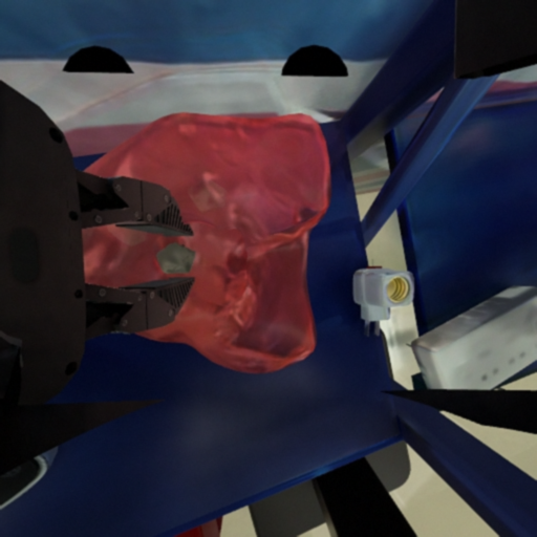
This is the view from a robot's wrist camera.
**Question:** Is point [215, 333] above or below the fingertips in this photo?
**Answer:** Below

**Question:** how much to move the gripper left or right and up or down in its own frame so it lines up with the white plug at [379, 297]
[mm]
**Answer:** Right: 193 mm and down: 40 mm

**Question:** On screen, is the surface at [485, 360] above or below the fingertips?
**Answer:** Below

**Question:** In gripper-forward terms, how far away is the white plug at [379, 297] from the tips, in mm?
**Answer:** About 8 mm

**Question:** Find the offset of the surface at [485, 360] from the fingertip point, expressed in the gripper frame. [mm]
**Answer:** Right: 331 mm, down: 118 mm and forward: 40 mm

